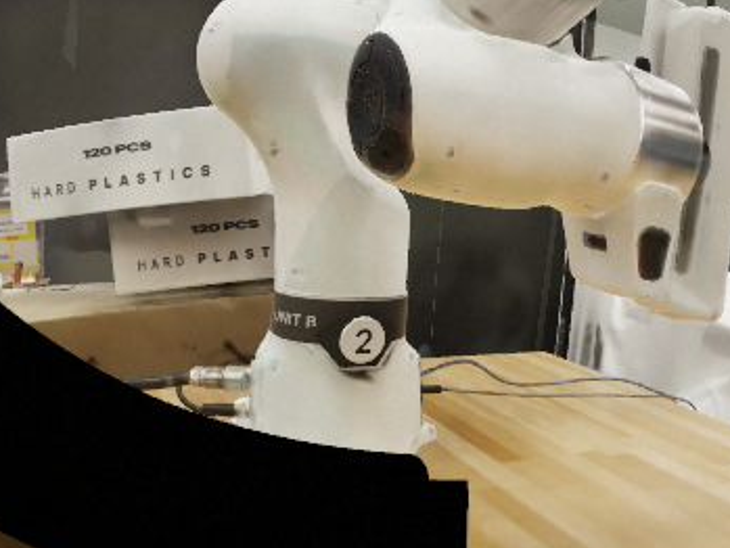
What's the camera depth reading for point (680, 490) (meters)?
0.509

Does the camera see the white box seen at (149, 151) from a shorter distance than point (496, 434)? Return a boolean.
false

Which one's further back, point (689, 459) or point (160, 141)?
point (160, 141)

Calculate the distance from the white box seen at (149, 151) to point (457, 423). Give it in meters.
0.487

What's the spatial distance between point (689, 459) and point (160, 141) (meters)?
0.687

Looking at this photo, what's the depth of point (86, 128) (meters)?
0.814

